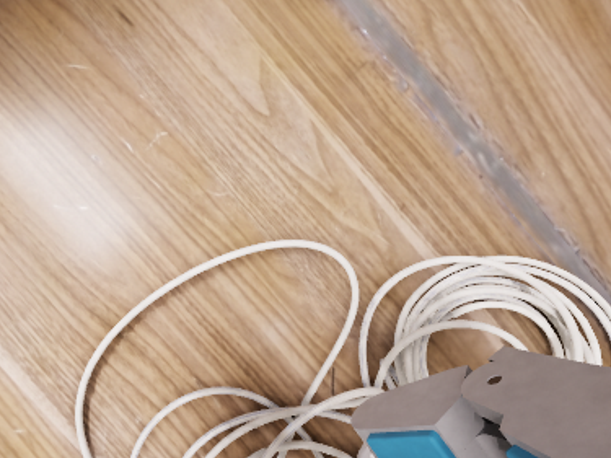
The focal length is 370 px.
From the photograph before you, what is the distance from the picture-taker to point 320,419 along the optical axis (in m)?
0.286

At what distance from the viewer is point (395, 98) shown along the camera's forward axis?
0.978ft

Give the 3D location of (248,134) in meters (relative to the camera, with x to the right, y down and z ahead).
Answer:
(-0.047, -0.067, 0.264)

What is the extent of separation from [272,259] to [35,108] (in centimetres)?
19.7

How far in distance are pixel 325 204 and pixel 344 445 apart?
18.0 cm

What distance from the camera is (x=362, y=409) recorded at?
10.8 centimetres

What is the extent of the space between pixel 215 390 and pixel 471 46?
312 millimetres

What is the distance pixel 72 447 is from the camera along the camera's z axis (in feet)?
0.751

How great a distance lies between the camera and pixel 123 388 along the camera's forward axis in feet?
0.786

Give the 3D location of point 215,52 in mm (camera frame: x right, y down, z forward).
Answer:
(-69, -124, 256)

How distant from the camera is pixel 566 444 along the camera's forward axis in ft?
0.218

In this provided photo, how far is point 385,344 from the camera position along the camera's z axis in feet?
0.985

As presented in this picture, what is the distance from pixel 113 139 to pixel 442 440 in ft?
0.801

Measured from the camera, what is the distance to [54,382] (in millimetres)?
224

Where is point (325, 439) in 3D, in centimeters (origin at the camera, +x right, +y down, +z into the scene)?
(0.6, 15.6, 28.7)

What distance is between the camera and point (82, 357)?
23.0cm

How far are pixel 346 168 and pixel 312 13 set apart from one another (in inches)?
4.44
